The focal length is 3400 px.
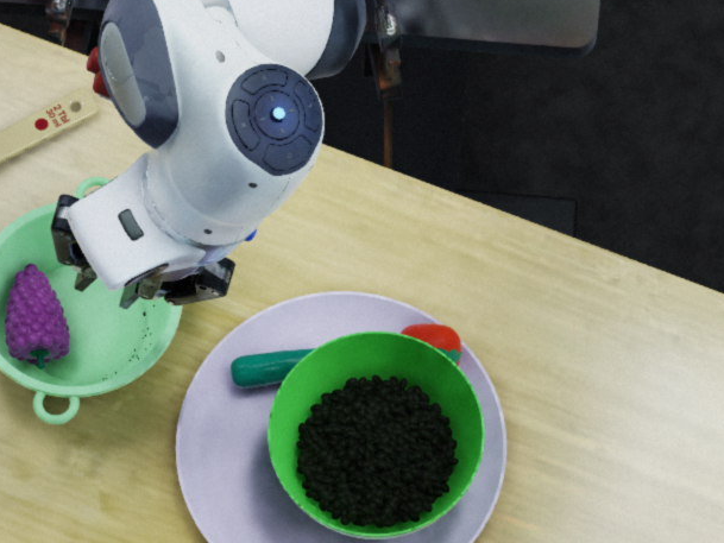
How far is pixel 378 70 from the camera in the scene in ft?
9.077

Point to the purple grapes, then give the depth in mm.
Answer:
(45,329), 2547 mm

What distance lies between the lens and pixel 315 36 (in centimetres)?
225.7

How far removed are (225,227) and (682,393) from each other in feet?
1.561

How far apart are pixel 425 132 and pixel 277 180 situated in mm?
1228

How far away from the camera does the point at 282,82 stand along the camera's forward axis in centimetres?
218.2

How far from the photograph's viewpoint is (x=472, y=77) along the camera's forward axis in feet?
11.671

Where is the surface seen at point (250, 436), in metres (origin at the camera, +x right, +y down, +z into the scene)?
(-0.084, 0.124, 2.556)

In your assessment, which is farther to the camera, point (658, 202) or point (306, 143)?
point (658, 202)

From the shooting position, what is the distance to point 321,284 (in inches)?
102.57

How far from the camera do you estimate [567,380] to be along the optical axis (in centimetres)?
257.6

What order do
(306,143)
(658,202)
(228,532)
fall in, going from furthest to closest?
(658,202)
(228,532)
(306,143)

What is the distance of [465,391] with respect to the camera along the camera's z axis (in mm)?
2506

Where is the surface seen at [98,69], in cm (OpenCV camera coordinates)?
(-18.1, -13.9, 234.0)

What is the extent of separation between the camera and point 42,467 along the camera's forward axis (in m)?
2.550

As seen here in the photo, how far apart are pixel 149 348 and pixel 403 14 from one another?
1.201ft

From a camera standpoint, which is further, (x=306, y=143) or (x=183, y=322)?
(x=183, y=322)
